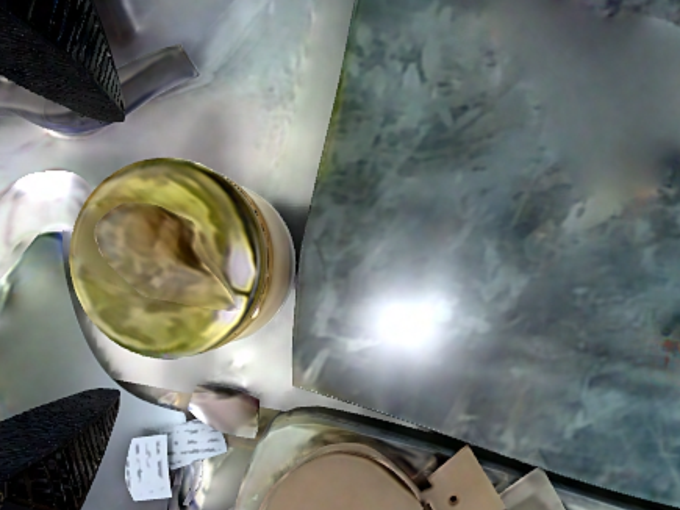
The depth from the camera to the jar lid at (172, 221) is 8.1 inches.
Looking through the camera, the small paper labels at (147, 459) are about 10.9 inches away.
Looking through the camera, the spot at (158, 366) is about 11.5 inches away.
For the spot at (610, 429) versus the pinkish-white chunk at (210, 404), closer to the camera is the spot at (610, 429).
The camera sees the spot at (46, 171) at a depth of 11.8 inches.
